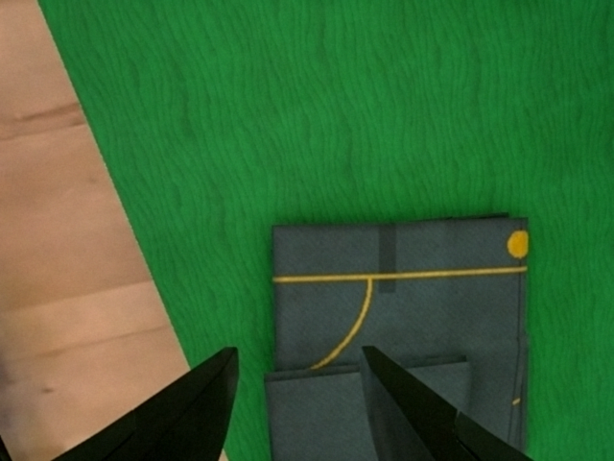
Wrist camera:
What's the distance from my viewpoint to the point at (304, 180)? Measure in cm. About 16.7 cm
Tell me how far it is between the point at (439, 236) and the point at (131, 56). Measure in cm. About 19.0 cm
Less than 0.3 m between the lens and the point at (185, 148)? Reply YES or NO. YES
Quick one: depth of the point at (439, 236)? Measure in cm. About 16.6 cm
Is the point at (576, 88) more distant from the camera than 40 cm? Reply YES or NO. NO
